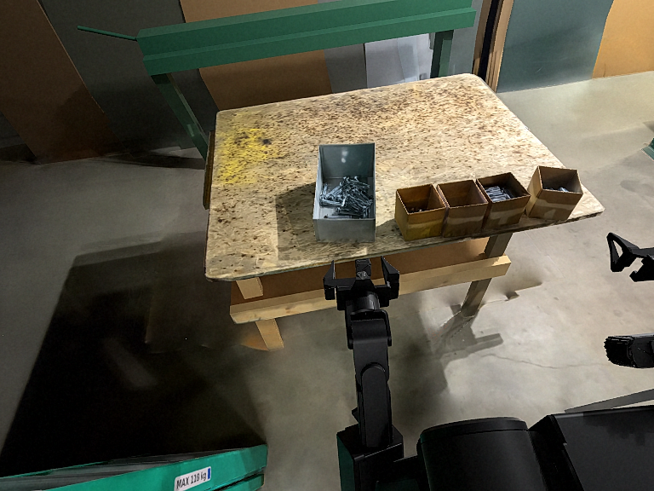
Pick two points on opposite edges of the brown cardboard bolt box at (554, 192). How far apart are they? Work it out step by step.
Real span ≈ 15.2 cm
Endpoints: (552, 219), (557, 168)
Span in the image = √((557 - 552)² + (219 - 168)²) = 51 px
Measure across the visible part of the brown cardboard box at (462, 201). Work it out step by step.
Real span ≈ 16.0 cm
Endpoints: (460, 180), (466, 235)
Span in the image = √((466 - 460)² + (235 - 180)²) = 55 px
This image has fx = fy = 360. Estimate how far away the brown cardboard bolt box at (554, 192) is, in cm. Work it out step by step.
Distance from the camera = focal length · real span / span in the image = 360 · 15.2 / 51 = 107.3 cm
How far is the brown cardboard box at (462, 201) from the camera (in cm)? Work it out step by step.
Distance from the camera = focal length · real span / span in the image = 360 · 16.0 / 55 = 104.7 cm
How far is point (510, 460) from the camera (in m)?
0.352
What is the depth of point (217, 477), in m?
1.026
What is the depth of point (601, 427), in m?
0.365
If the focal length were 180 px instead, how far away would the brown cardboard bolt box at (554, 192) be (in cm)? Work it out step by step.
Distance from the camera = focal length · real span / span in the image = 180 · 15.2 / 51 = 53.6 cm
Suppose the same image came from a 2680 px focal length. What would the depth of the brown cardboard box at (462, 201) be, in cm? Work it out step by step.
Distance from the camera = focal length · real span / span in the image = 2680 · 16.0 / 55 = 779.6 cm
